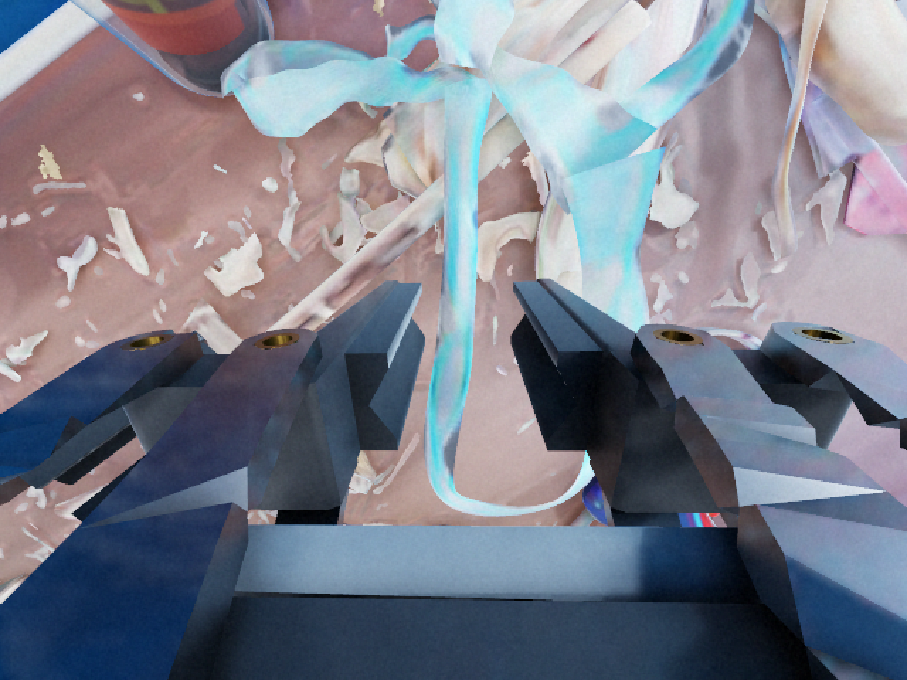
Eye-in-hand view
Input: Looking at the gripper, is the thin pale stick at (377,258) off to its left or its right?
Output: left
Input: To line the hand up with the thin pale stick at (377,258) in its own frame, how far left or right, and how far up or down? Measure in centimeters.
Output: 3.3 centimeters left, 1.5 centimeters up
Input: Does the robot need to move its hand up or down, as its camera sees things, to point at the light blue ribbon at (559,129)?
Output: up
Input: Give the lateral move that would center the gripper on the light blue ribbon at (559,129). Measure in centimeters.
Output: 2.8 centimeters right
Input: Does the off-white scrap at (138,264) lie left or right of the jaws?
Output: left
